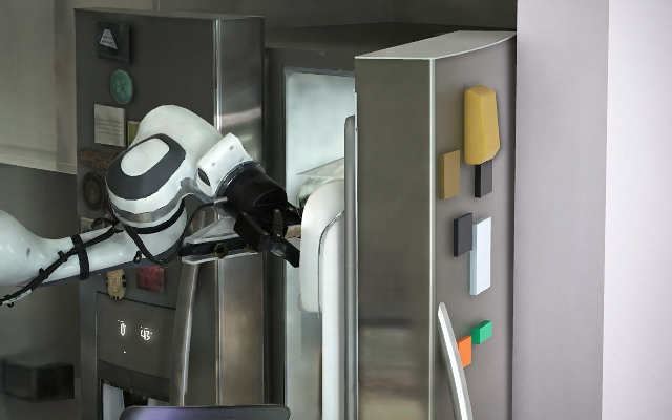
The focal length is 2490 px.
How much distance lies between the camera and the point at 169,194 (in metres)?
3.310

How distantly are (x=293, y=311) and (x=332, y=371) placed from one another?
30.76 inches

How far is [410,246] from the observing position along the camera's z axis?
304.3 cm

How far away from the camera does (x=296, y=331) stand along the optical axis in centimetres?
391.7

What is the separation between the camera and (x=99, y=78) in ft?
13.240

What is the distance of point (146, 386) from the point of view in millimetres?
3991

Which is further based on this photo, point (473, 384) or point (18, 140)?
point (18, 140)

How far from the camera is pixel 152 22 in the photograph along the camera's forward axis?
12.783 feet

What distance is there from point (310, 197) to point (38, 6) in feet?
6.050

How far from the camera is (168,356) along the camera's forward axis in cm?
394.2

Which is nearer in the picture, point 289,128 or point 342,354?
point 342,354

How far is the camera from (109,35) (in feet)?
13.068

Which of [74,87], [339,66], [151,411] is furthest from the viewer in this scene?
[74,87]

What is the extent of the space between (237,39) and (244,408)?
1.159 meters

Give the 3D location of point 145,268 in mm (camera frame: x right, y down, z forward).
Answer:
(-303, 93, 3963)

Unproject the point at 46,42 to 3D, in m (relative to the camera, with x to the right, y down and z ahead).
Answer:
(-0.561, -0.325, 4.839)

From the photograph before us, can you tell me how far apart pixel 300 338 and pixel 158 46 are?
1.671ft

